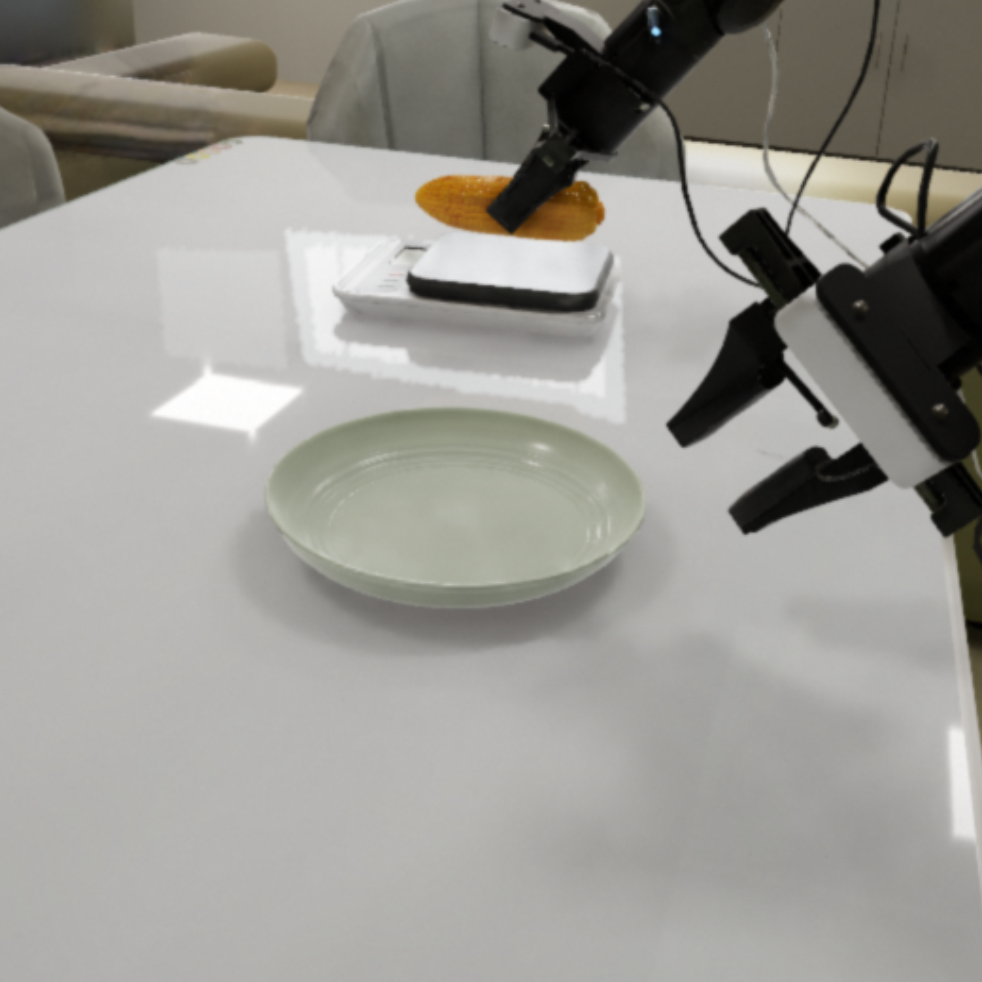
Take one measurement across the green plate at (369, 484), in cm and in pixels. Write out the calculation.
True size ~ 18.6 cm
Edges: (266, 507), (645, 507)
Apparent size = 645 - 266 = 379 px
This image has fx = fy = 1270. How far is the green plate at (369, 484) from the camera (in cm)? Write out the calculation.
Depth = focal length * true size / apparent size = 1270 * 18.6 / 379 = 62.3 cm
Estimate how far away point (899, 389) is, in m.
0.442
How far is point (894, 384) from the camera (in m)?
0.442
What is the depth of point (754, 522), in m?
0.554
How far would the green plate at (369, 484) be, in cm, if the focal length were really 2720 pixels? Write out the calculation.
Depth = focal length * true size / apparent size = 2720 * 18.6 / 379 = 133.5 cm
